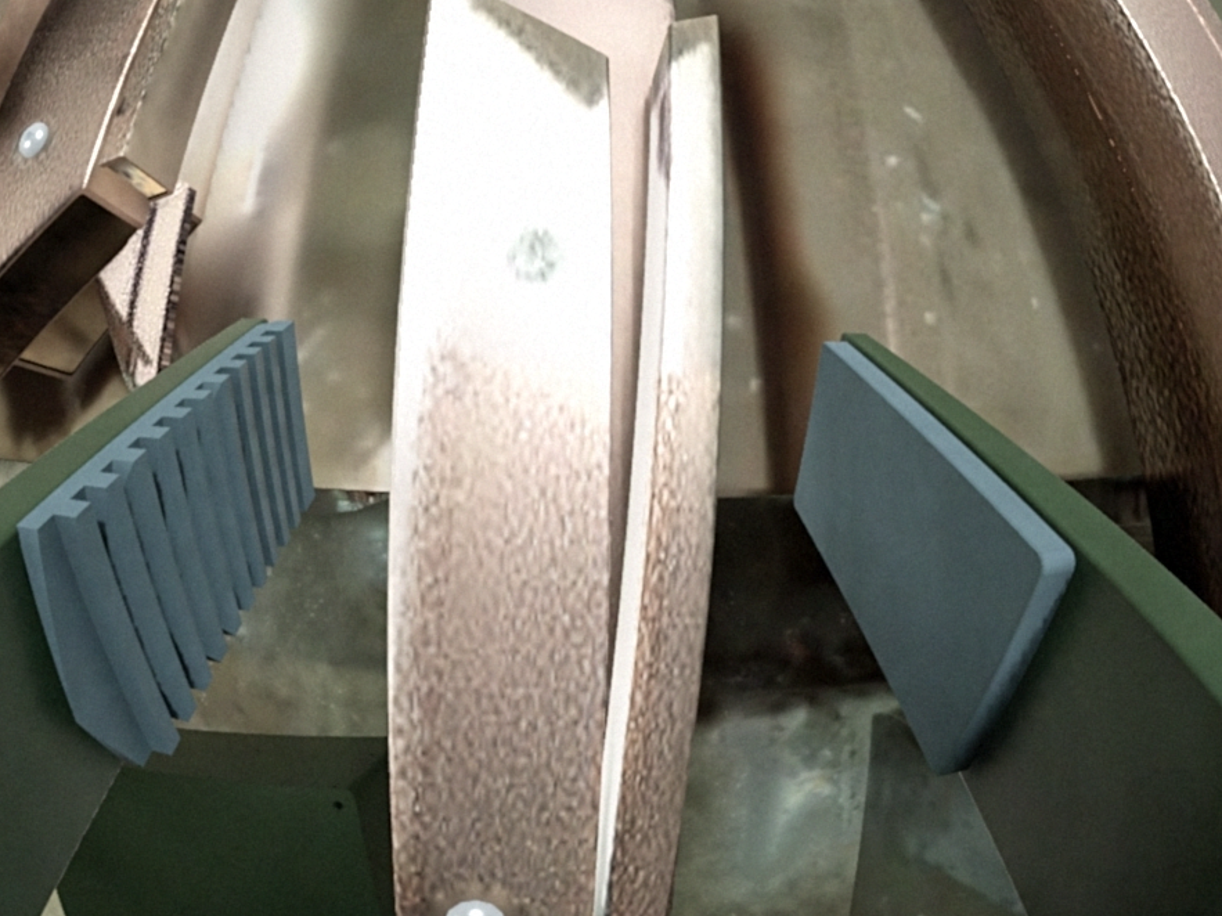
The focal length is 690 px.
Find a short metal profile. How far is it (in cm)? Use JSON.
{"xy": [527, 312], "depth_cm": 9.2}
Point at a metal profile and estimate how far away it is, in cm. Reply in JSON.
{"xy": [209, 26], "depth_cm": 13.9}
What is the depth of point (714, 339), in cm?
9.7
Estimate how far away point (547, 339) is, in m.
0.091
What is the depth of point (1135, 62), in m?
0.091
